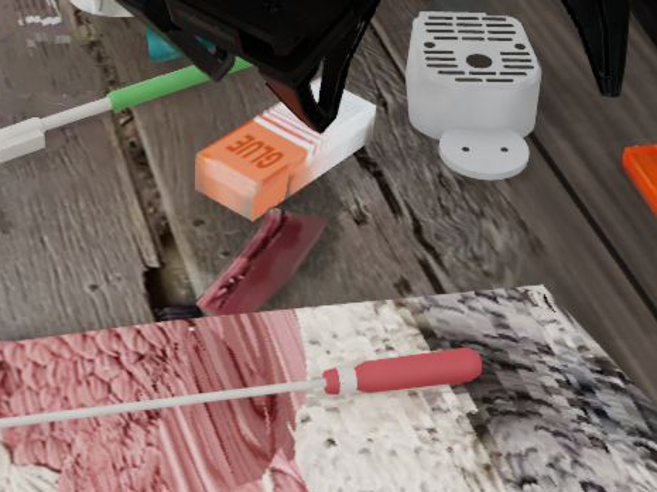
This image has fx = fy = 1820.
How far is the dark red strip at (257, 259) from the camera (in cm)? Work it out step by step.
Physical size ≈ 2.8 cm
Edge pixels: (240, 246), (286, 282)
Size in pixels = √((286 - 240)² + (282 - 246)²) = 58 px
Distance from the camera = focal length × physical size / size in pixels = 1820 × 2.8 / 58 = 87.9 cm
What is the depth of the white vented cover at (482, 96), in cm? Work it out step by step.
Physical size ≈ 7.0 cm
Edge pixels: (406, 86), (536, 103)
Size in pixels = √((536 - 406)² + (103 - 86)²) = 131 px
Distance from the camera = focal length × physical size / size in pixels = 1820 × 7.0 / 131 = 97.3 cm
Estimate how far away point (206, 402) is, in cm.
75.0
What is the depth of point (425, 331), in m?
0.796
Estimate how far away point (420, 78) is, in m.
0.932
